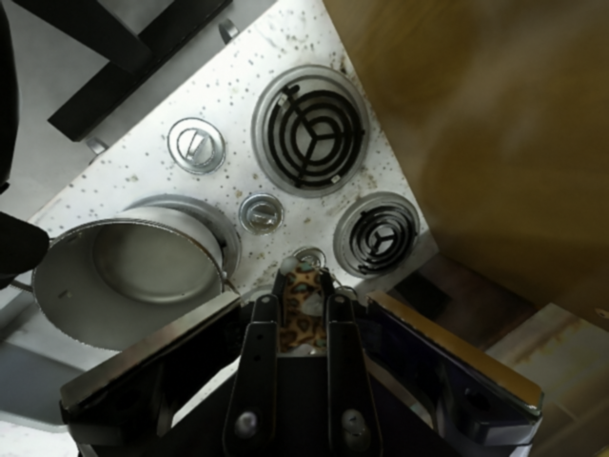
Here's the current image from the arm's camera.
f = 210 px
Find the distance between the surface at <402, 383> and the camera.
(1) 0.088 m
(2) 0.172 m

1

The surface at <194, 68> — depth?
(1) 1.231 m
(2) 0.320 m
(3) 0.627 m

3

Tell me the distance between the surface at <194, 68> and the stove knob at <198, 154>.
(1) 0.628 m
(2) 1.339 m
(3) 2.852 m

1

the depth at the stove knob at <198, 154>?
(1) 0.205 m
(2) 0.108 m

1

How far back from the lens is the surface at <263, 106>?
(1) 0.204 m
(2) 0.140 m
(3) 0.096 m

1

